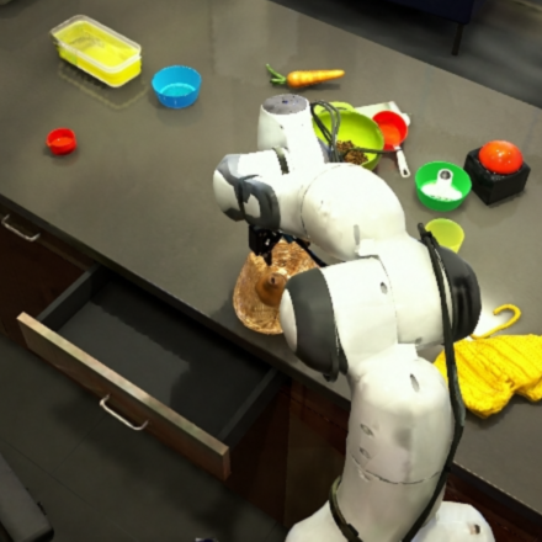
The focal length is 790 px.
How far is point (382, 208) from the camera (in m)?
0.856
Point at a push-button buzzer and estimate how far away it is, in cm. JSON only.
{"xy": [500, 177], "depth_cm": 167.7}
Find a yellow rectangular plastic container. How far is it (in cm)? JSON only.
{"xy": [79, 37], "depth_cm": 208.9}
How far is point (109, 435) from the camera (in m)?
2.341
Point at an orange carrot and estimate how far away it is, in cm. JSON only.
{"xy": [293, 78], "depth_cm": 195.4}
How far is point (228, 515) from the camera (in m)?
2.189
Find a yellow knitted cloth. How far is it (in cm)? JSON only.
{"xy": [527, 370], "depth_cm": 140.3}
